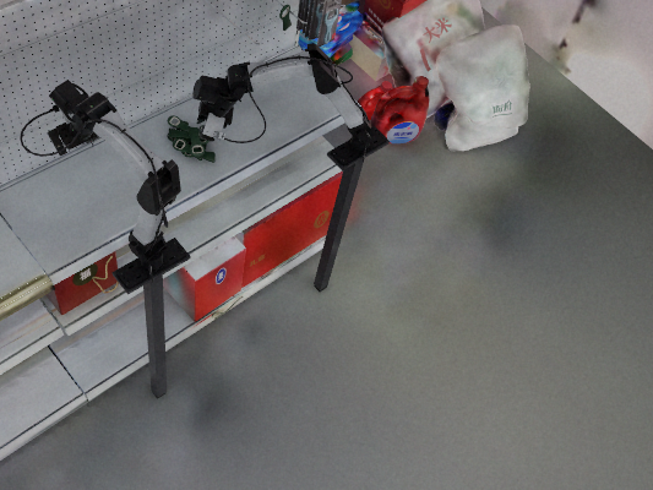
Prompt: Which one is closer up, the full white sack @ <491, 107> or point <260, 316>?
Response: point <260, 316>

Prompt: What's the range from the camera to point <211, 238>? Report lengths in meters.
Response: 2.79

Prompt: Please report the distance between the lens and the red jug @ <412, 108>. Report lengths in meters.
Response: 3.75

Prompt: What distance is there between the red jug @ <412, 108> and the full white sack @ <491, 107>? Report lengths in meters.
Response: 0.40

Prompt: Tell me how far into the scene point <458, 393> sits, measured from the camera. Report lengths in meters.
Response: 3.26

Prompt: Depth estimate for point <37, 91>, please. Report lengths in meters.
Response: 2.26

